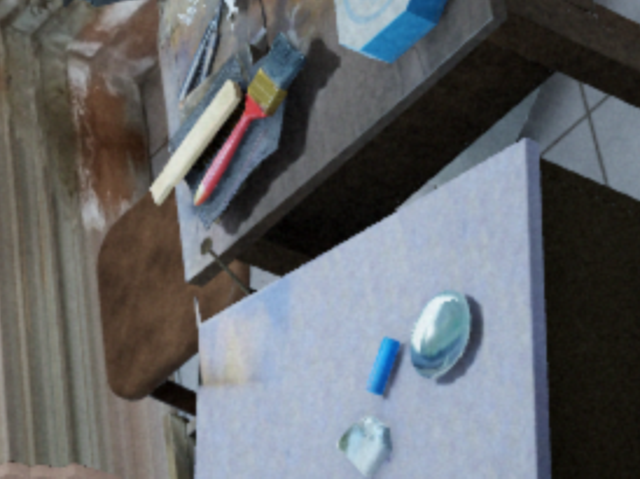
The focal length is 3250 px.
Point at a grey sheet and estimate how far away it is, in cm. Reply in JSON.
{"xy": [246, 153], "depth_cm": 347.6}
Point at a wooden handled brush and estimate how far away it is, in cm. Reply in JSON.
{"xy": [192, 155], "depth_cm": 350.9}
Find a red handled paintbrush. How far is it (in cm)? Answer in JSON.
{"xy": [260, 94], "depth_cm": 346.3}
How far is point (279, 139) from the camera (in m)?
3.436
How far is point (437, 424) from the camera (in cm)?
308.1
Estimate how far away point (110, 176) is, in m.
5.198
